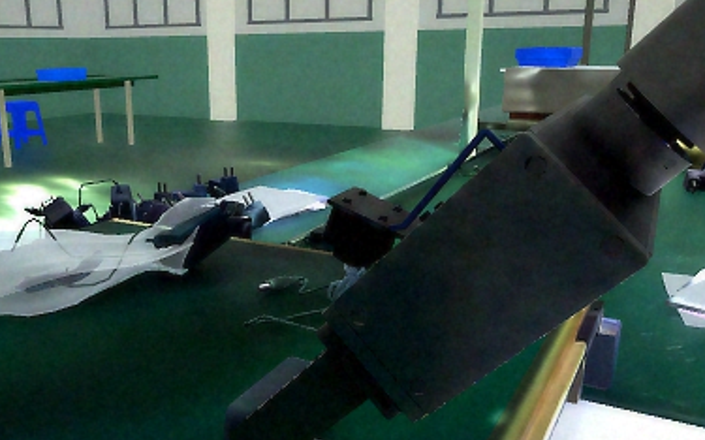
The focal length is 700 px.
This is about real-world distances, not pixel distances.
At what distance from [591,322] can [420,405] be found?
14.47 inches

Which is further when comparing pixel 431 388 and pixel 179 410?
pixel 179 410

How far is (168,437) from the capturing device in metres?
0.34

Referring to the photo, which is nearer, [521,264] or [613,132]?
[521,264]

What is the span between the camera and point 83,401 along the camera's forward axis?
37.2 cm

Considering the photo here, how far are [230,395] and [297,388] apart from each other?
134 mm

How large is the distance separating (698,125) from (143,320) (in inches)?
15.03

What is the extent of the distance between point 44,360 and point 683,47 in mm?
380

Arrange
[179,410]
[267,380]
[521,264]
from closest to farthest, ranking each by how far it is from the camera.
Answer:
[521,264]
[267,380]
[179,410]

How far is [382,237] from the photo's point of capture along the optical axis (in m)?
0.27

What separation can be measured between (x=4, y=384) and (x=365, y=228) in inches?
10.03

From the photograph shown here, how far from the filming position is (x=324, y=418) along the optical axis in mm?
264

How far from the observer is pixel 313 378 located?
0.858ft

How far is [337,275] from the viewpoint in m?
0.60

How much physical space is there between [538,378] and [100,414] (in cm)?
25.1

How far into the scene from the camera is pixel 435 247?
198mm

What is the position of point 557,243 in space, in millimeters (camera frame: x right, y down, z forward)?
(51, 6, 185)

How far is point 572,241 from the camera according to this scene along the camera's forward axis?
0.18 meters

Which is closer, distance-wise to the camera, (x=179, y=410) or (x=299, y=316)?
(x=179, y=410)

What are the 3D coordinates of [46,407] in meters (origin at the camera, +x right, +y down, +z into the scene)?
(-0.167, 0.102, 0.364)

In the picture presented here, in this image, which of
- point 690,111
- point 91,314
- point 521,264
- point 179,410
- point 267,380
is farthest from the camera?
point 91,314

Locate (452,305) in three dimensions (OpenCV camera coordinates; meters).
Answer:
(0.027, 0.024, 0.200)

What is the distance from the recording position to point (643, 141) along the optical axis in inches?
8.78
